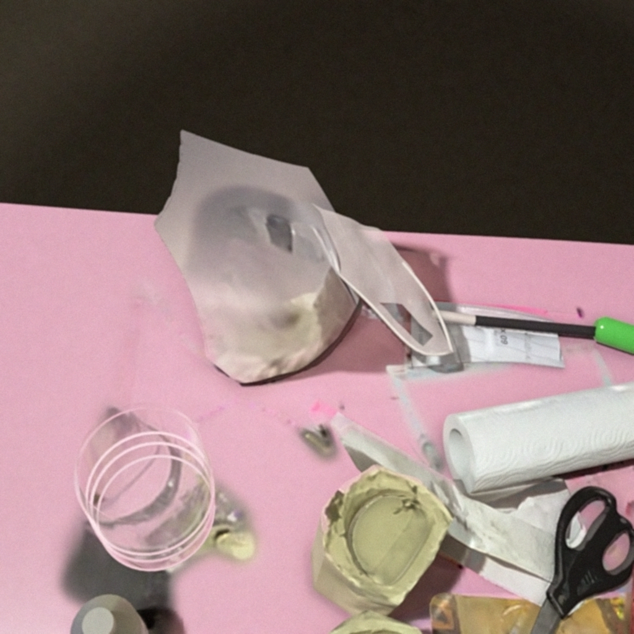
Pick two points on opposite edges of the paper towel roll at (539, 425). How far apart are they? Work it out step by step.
Physical span ~ 6.3 cm
Edge pixels: (535, 398), (549, 475)
Apparent span = sqrt((549 - 535)**2 + (475 - 398)**2) = 78 px
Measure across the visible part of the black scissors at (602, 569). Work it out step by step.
Physical span ~ 6.1 cm
Edge pixels: (554, 557), (630, 576)
Apparent span = sqrt((630 - 554)**2 + (576 - 557)**2) = 78 px
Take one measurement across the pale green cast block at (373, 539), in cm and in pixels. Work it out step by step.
Physical span ~ 7.7 cm
Edge pixels: (325, 503), (420, 575)
Apparent span = sqrt((420 - 325)**2 + (575 - 503)**2) = 119 px
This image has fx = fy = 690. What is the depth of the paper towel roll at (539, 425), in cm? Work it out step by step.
Distance from the camera = focal length * physical span / apparent span = 690 * 6.3 / 78 = 55.7 cm
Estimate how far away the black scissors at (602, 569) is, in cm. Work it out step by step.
Distance from the camera = focal length * physical span / apparent span = 690 * 6.1 / 78 = 54.0 cm
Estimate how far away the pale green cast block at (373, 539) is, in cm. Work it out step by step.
Distance from the camera = focal length * physical span / apparent span = 690 * 7.7 / 119 = 44.6 cm
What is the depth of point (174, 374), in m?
0.605
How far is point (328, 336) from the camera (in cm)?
61.5
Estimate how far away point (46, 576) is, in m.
0.507
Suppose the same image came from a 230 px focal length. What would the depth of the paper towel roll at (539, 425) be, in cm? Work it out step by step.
Distance from the camera = focal length * physical span / apparent span = 230 * 6.3 / 78 = 18.6 cm
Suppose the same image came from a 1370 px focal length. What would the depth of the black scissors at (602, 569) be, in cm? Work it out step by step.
Distance from the camera = focal length * physical span / apparent span = 1370 * 6.1 / 78 = 107.1 cm
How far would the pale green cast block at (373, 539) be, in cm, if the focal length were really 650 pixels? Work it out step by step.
Distance from the camera = focal length * physical span / apparent span = 650 * 7.7 / 119 = 42.1 cm
